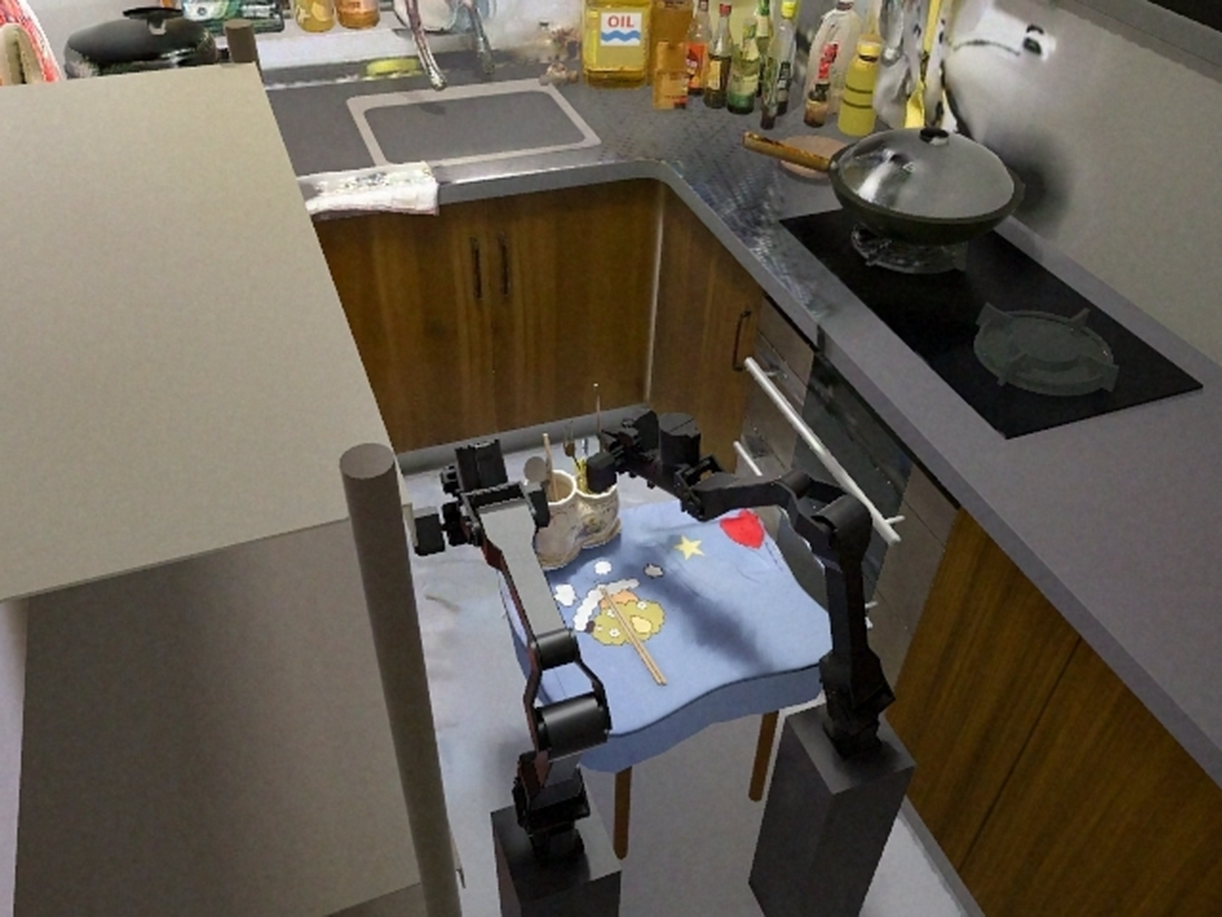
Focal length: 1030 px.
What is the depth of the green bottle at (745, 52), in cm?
229.1
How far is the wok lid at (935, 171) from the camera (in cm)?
183.4
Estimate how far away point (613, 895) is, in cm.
139.8
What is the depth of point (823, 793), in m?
1.48
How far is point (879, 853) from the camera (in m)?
1.65
